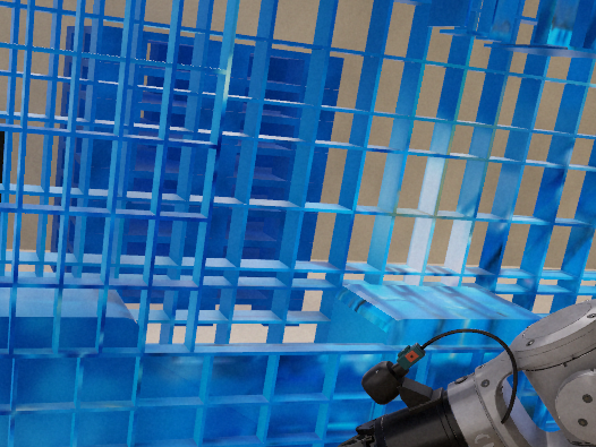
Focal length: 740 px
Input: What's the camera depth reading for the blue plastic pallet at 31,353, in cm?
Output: 59.0 centimeters.
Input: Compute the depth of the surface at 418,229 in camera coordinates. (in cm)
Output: 90.7 centimeters.
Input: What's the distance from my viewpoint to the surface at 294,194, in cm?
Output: 82.3 centimeters.
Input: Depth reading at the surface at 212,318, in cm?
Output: 79.9 centimeters.
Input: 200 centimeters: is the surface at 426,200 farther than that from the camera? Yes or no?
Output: No.
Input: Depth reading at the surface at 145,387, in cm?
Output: 66.0 centimeters.
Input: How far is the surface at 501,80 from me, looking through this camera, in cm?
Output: 88.2 centimeters.
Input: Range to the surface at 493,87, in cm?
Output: 89.3 centimeters.
